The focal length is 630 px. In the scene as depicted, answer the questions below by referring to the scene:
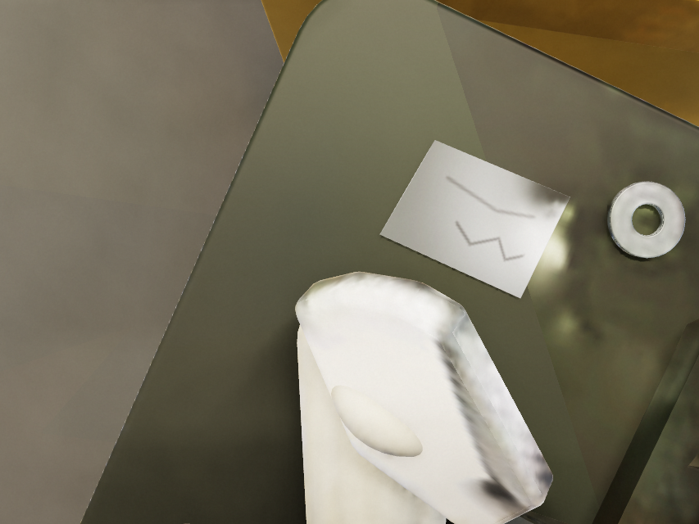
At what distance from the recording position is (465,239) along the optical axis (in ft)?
0.536

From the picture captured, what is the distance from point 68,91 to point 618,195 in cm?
115.7

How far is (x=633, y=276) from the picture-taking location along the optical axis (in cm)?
16.5

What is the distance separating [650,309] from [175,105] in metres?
1.083

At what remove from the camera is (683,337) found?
165 mm

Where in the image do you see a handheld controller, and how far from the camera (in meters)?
[468, 453], 0.102 meters

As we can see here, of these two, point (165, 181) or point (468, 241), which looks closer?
point (468, 241)

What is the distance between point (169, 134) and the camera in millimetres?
1137

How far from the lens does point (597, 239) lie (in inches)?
6.49

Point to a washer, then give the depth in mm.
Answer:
(628, 199), 162 mm

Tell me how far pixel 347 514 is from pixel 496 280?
68mm

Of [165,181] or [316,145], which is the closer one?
[316,145]

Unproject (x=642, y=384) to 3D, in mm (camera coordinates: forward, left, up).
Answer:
(167, -78, -32)

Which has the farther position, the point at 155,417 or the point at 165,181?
the point at 165,181

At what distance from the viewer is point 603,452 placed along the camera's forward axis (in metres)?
0.168

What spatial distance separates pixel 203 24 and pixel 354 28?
1.063 m

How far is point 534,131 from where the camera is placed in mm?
163

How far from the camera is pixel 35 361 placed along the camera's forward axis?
3.798ft

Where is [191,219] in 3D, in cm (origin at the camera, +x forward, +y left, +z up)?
(114.6, 28.4, 7.6)
